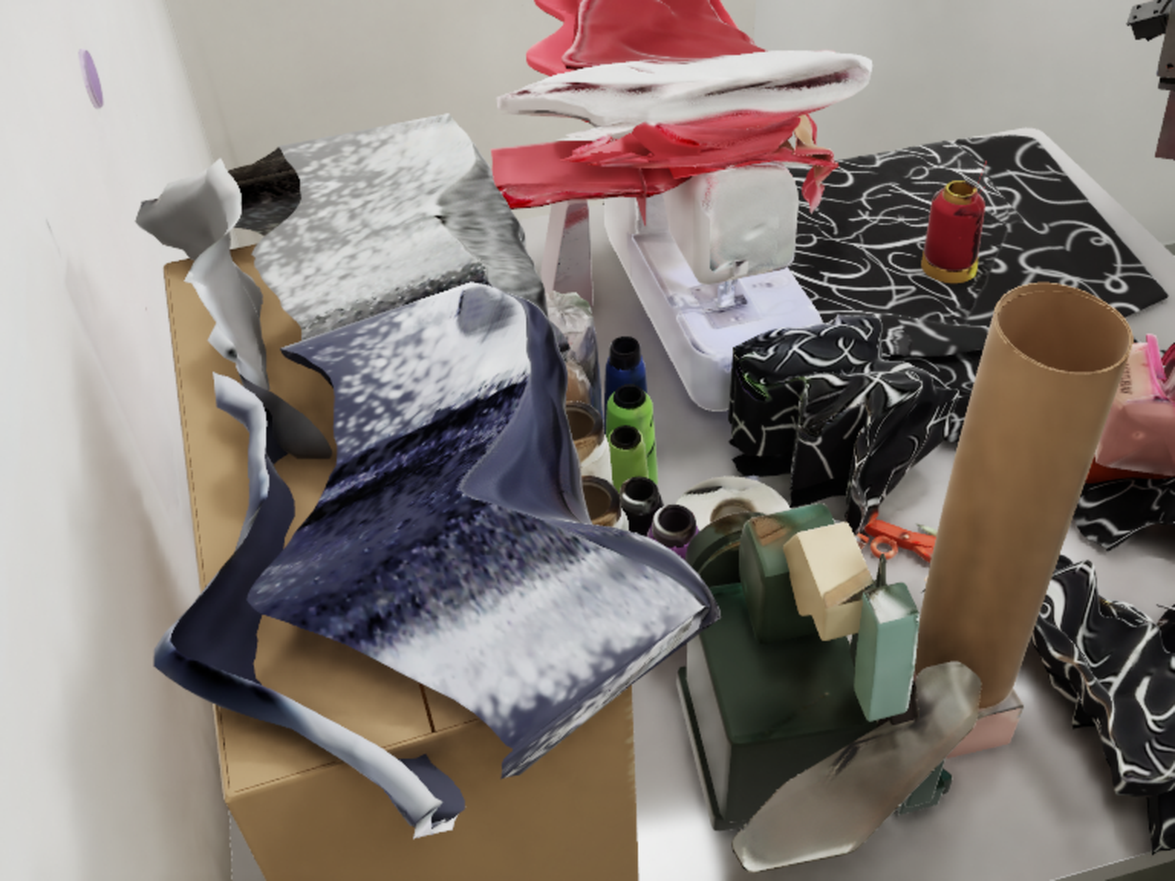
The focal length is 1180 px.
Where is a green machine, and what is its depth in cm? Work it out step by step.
Location: (833, 725)
Edge pixels: (786, 510), (866, 839)
Apparent size = √((866 − 786)² + (839 − 510)²) = 339 px
Physical size ≈ 21.2 cm
Depth = focal length × physical size ÷ apparent size = 1180 × 21.2 ÷ 339 = 73.8 cm
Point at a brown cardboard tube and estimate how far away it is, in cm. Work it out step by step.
Location: (978, 571)
Edge pixels: (951, 472), (1073, 514)
Apparent size = √((1073 − 951)² + (514 − 472)²) = 129 px
Physical size ≈ 7.5 cm
Depth = focal length × physical size ÷ apparent size = 1180 × 7.5 ÷ 129 = 68.6 cm
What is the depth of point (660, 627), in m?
0.530
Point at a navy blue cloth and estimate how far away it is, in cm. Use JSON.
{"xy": [459, 566], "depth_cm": 54.3}
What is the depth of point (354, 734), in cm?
50.2
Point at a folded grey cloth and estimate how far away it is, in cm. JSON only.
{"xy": [343, 231], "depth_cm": 69.8}
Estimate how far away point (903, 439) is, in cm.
103.1
